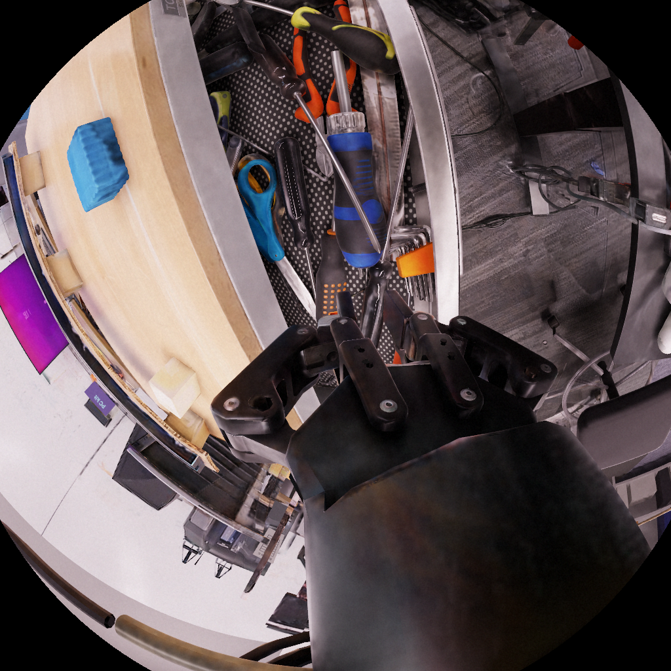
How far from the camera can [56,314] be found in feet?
0.84

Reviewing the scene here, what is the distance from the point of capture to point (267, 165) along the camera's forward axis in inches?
7.63

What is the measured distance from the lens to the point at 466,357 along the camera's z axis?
0.417 feet

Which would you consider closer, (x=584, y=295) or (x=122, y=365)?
(x=584, y=295)

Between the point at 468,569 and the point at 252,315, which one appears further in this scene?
the point at 252,315

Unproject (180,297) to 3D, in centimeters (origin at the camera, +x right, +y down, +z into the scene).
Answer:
(-12.7, -3.1, 18.9)

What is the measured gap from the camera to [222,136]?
189 mm

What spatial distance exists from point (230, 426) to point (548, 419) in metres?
1.78

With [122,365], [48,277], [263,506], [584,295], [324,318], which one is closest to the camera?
[324,318]

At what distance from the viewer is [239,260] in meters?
0.18

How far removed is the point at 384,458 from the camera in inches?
2.42

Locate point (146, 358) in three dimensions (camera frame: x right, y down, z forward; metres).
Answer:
(-0.291, 0.036, 0.333)

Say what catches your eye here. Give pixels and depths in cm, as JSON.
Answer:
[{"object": "long curved strip", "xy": [190, 428], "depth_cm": 36.7}, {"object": "bright blue sponge", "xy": [107, 163], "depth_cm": 10.7}, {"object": "black handled screwdriver", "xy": [288, 166], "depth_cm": 18.8}, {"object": "high stool", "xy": [606, 441], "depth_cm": 49.9}]

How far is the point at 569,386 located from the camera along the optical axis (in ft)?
2.44

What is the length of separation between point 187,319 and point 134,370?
0.37m

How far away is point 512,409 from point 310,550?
7.2 cm

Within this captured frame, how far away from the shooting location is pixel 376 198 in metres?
0.18

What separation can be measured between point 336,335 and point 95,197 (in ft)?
0.64
